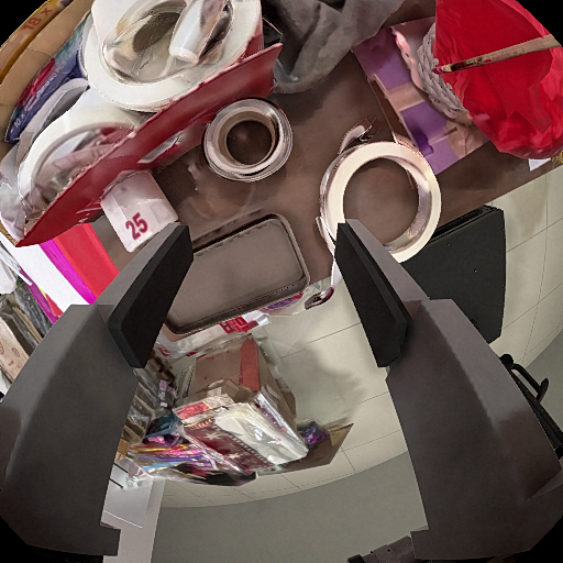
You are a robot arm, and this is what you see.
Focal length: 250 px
- How far into the scene is the small white container at (x=133, y=192), counting from the camera? I need it in inches.
- About 5.8 in.
- Which one's nearer, the cream tape roll at (x=410, y=246) or pixel (x=412, y=384)?
- Pixel (x=412, y=384).
- Work out how far the small roll at (x=258, y=107) is from the camera's viewpoint. I need it in inches.
- About 4.9 in.
- Tell me which of pixel (x=61, y=169) and pixel (x=494, y=91) is more distant from the lens.
- Pixel (x=61, y=169).
